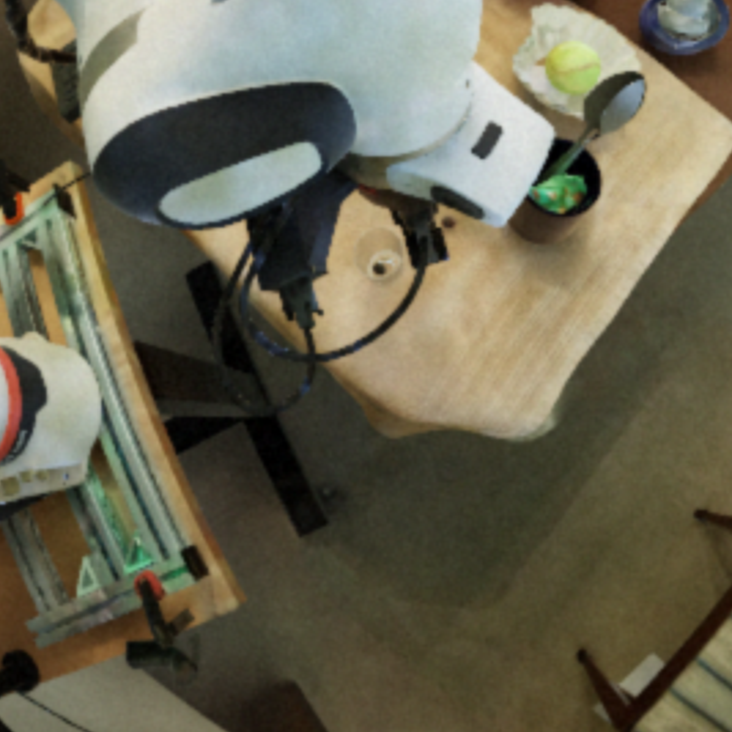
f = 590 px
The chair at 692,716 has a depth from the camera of 81 centimetres.
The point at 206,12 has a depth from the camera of 17 centimetres.
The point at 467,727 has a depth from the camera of 129 centimetres.
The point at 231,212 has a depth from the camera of 25 centimetres.
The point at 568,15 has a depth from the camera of 58 centimetres.
